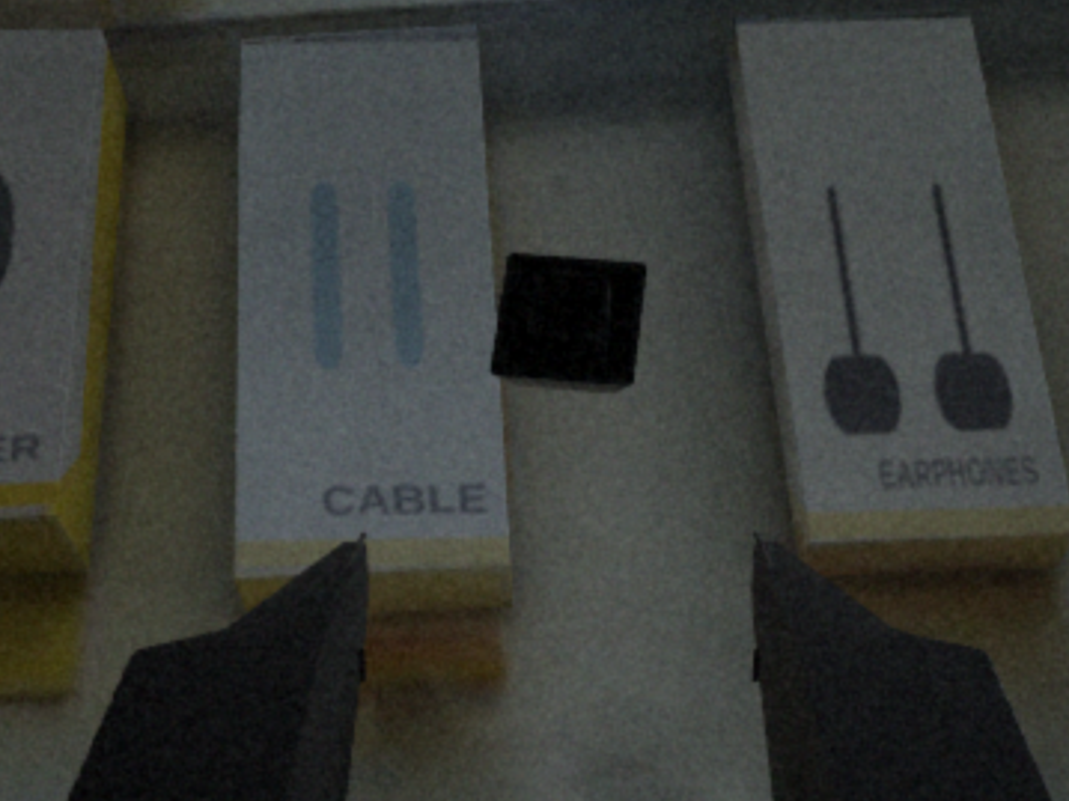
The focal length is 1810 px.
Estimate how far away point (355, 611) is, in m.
0.14
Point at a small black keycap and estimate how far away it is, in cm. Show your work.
Pixel: (543, 314)
Opposite edges: (497, 316), (640, 330)
Size in pixels = sqrt((640 - 497)**2 + (330 - 316)**2) = 144 px
Actual size ~ 1.8 cm
Distance = focal length * actual size / size in pixels = 1810 * 1.8 / 144 = 22.6 cm
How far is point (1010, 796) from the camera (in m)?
0.10
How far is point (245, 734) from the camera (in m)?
0.11
